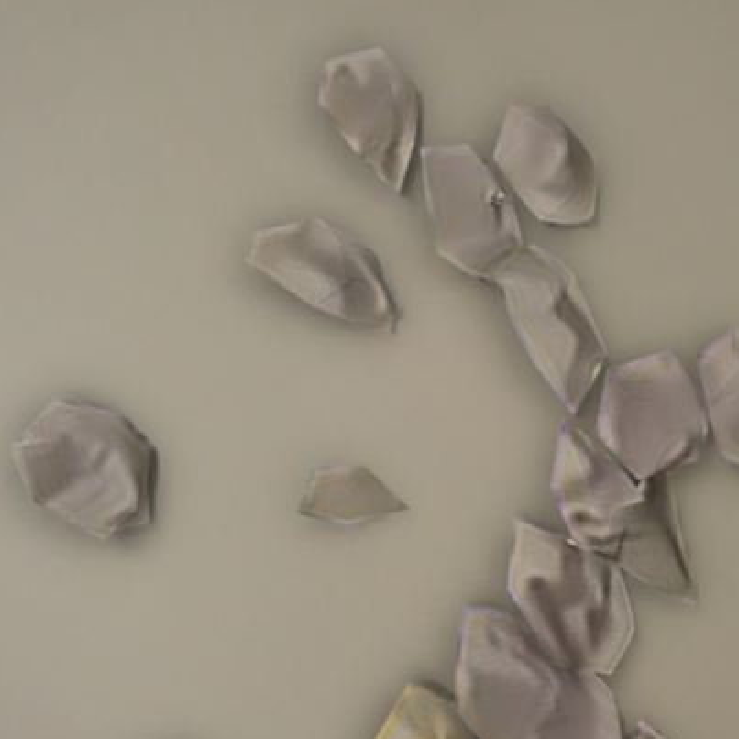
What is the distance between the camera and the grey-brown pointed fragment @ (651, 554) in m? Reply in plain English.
That's 0.275 m.
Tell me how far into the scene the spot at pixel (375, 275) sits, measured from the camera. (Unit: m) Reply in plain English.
About 0.290 m.
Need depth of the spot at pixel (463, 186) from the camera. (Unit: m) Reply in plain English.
Maybe 0.291 m.
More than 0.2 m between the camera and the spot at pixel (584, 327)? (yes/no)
yes
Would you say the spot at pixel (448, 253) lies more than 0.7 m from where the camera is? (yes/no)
no
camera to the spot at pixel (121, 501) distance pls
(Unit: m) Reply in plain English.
0.278 m or so.
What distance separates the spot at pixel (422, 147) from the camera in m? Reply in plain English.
Its depth is about 0.294 m.
